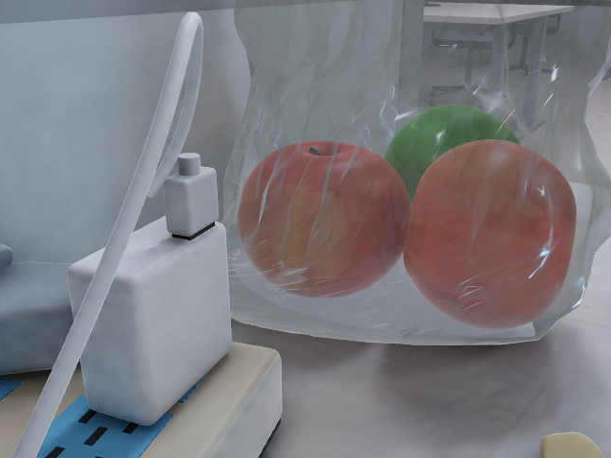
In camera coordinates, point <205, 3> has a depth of 30.0 centimeters.
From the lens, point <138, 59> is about 27.4 centimeters away.
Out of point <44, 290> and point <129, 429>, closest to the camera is point <129, 429>.
